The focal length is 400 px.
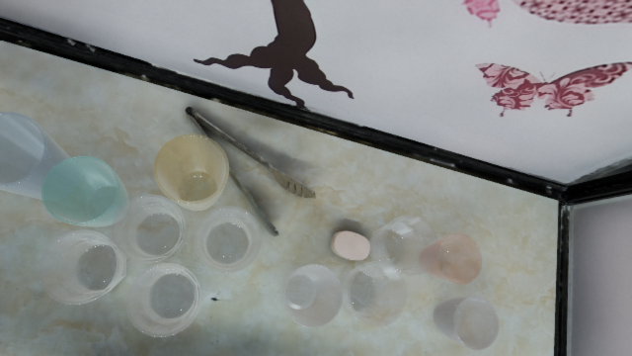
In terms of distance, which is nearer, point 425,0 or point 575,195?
point 425,0

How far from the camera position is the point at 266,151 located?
0.631 m

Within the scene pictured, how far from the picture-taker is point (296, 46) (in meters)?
0.553

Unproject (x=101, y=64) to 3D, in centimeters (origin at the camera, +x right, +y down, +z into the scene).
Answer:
(-33.3, -17.5, 61.5)

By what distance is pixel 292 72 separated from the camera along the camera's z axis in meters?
0.607

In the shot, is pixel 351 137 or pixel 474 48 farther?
pixel 351 137

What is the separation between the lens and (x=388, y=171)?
67.2cm

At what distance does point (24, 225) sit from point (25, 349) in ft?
0.514

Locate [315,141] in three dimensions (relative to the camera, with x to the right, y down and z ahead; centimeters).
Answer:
(-0.1, -5.9, 65.4)

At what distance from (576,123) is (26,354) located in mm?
829

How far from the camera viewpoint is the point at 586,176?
758mm

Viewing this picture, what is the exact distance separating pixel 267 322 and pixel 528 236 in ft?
1.571

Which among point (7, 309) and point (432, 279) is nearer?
point (7, 309)

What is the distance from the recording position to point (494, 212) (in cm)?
70.1

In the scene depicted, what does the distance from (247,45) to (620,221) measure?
0.693m

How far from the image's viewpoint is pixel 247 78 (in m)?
0.635

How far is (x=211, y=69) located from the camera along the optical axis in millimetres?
629
